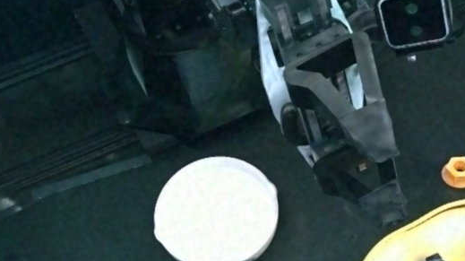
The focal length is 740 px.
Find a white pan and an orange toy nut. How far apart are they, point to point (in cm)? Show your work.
White pan: pixel (210, 213), depth ~ 71.9 cm
Orange toy nut: pixel (447, 175), depth ~ 72.1 cm
Difference across the image ~ 23.6 cm
Depth difference = 72.1 - 71.9 = 0.2 cm
Distance = sqrt(difference across the image**2 + depth difference**2) = sqrt(23.6**2 + 0.2**2) = 23.6 cm
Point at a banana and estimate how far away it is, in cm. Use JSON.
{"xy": [397, 258], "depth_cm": 34.5}
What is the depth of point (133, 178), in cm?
77.3
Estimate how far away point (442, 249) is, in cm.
35.1
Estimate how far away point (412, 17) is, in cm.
48.4
